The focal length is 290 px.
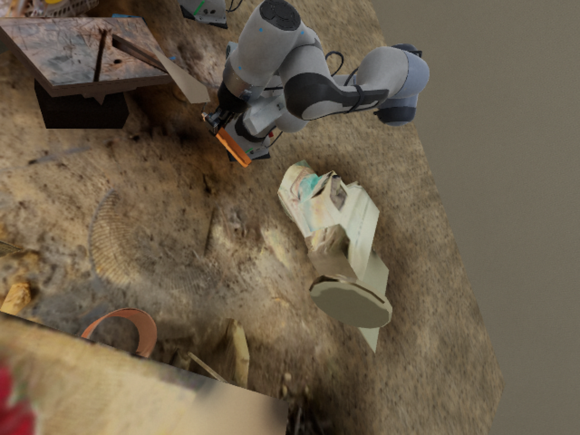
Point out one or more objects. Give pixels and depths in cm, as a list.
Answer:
- brown wooden structure (84,91): 68.3 cm

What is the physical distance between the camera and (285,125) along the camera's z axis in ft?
2.884

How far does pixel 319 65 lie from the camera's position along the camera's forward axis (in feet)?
1.776

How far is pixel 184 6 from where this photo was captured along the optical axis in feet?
3.798

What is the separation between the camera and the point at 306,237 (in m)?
1.013

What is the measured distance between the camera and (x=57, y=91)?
629 mm

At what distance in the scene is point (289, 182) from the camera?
102.1cm

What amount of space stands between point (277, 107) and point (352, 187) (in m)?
0.479

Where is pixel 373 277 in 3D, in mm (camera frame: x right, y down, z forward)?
(352, 253, 1227)

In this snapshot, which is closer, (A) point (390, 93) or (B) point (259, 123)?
(B) point (259, 123)

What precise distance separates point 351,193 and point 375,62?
451 millimetres

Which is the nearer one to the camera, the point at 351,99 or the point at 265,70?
the point at 265,70

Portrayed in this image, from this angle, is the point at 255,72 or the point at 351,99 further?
the point at 351,99

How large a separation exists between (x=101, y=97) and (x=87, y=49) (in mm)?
120

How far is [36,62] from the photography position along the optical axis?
595 mm

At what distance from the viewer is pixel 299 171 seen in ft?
3.482

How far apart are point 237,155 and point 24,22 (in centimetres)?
49.9

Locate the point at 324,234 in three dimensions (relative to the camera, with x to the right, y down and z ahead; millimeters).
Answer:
(117, 56, 979)
